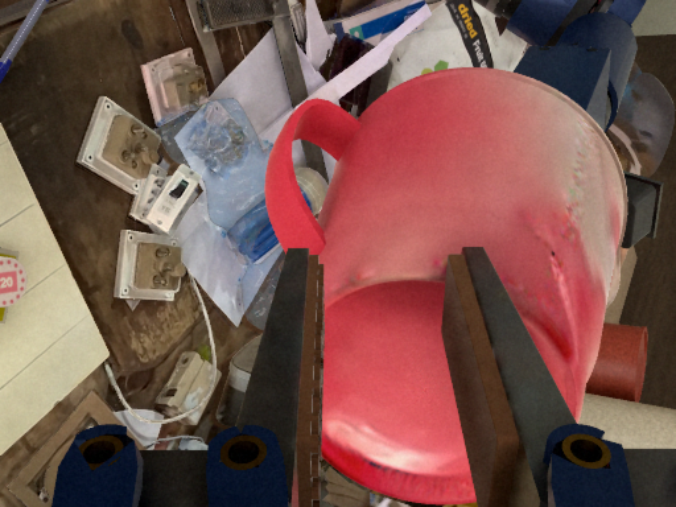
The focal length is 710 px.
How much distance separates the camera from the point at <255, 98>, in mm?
about 829 mm
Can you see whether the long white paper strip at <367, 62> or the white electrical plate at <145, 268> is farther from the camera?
the long white paper strip
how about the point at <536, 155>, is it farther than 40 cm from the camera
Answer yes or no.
no
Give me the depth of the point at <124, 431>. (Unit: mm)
about 94 mm
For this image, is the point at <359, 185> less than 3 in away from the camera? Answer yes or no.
no
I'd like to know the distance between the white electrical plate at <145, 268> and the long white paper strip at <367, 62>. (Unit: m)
about 0.383 m
